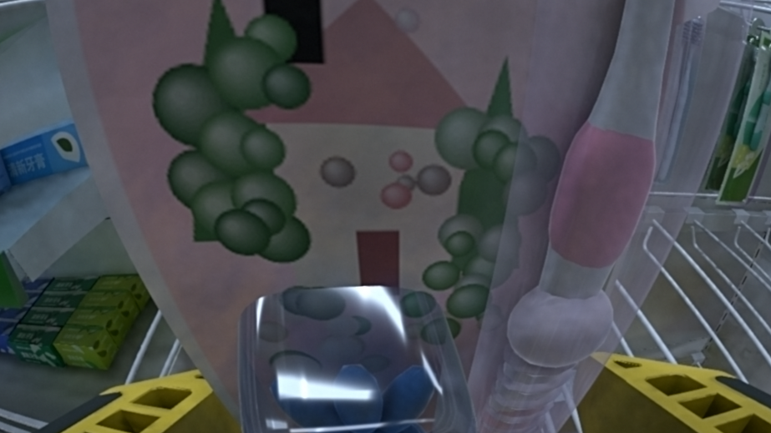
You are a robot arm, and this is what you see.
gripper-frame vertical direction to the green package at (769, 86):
Up.
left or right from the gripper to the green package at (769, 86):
Right.
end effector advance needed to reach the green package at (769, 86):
9.2 inches.
